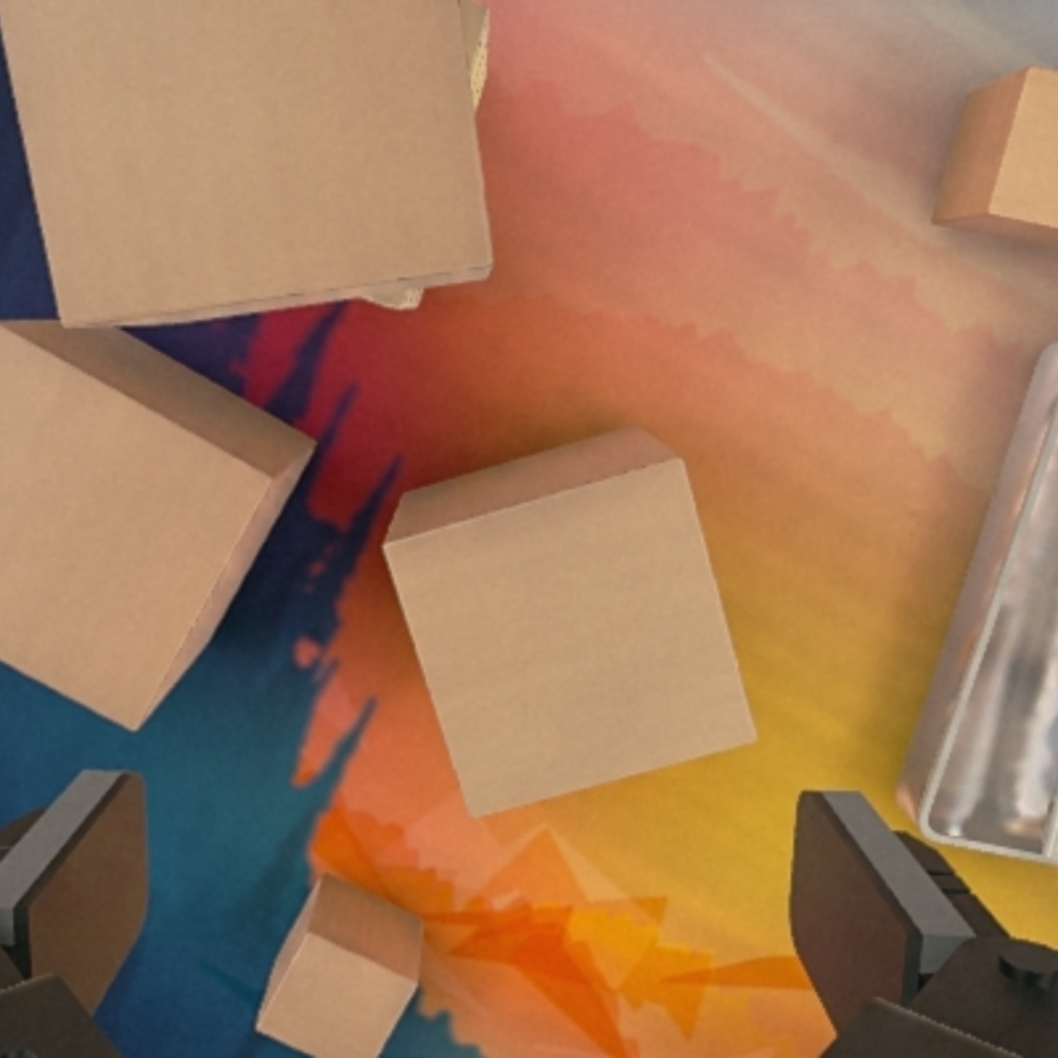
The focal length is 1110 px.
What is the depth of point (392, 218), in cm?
14.8
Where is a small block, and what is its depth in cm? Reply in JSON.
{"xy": [1046, 152], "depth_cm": 22.6}
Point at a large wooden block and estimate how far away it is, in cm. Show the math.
Pixel: (538, 638)
Endpoints: (418, 659), (713, 577)
Apparent size = √((713 − 418)² + (659 − 577)²) = 306 px
Real size ≈ 6.0 cm
Depth = focal length × real size / apparent size = 1110 × 6.0 / 306 = 21.8 cm
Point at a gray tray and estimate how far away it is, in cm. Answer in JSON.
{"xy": [1056, 548], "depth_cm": 25.6}
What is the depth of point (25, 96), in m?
0.146
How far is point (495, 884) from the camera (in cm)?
29.2
